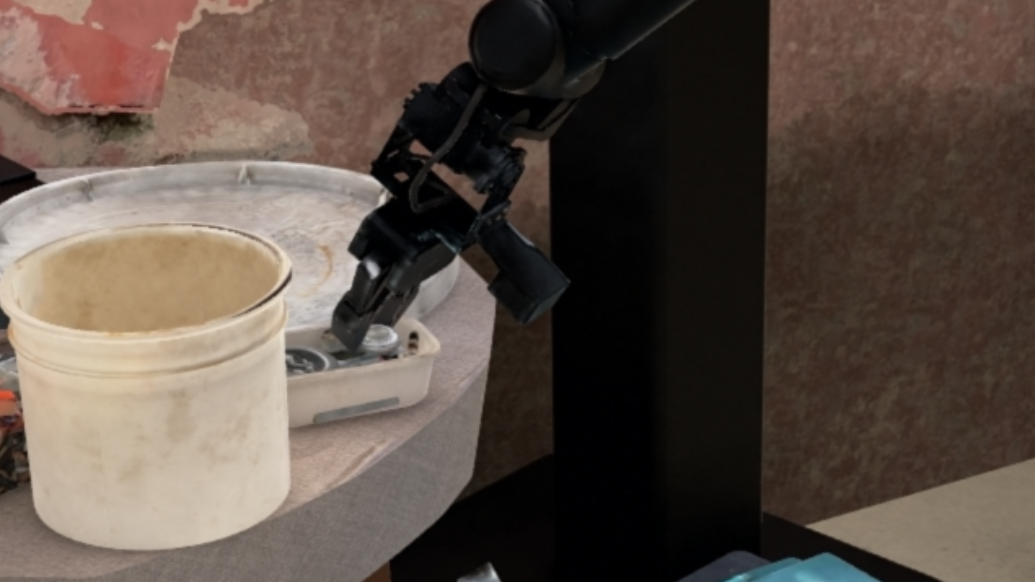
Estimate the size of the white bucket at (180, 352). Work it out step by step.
Real span ≈ 20.0 cm
Edges: (19, 385), (286, 385)
Span in the image = 286 - 19 = 267 px
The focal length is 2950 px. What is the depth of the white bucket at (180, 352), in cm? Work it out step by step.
Depth = focal length * real span / span in the image = 2950 * 20.0 / 267 = 221.0 cm
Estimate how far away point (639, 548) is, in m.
3.02
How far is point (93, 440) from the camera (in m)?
2.18
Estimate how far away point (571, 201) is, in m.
2.93
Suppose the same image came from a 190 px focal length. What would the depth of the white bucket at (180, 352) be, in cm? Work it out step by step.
Depth = focal length * real span / span in the image = 190 * 20.0 / 267 = 14.2 cm
